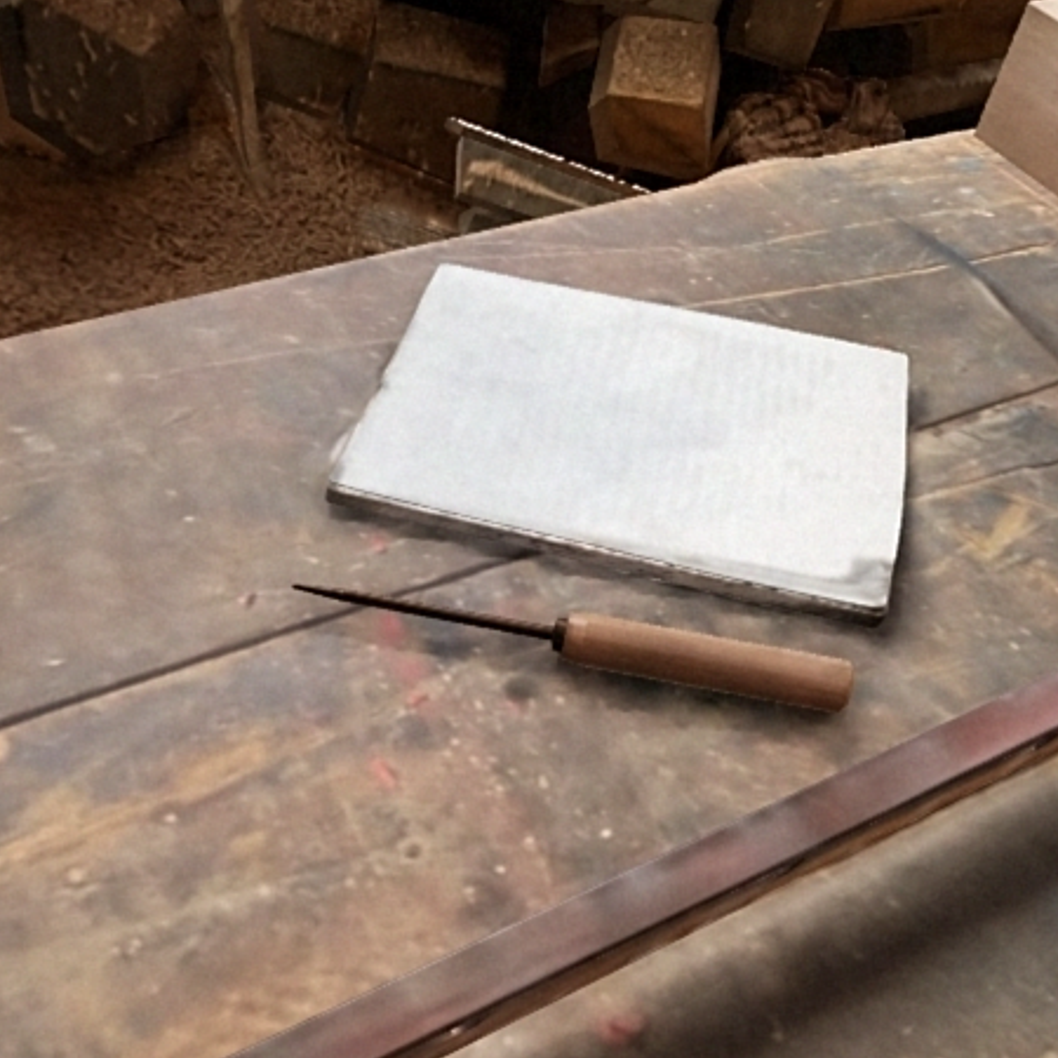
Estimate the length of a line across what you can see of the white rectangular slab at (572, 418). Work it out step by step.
Actual size ≈ 23.3 cm
Edges: (383, 375), (902, 494)
Apparent size = √((902 - 383)² + (494 - 375)²) = 532 px
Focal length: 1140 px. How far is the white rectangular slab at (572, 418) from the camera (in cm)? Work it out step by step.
Depth = focal length × actual size / apparent size = 1140 × 23.3 / 532 = 49.9 cm
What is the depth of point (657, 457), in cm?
49.5
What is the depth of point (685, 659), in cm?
42.0
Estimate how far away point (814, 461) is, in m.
0.499
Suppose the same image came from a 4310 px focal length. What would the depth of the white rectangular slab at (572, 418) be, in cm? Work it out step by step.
Depth = focal length × actual size / apparent size = 4310 × 23.3 / 532 = 188.8 cm
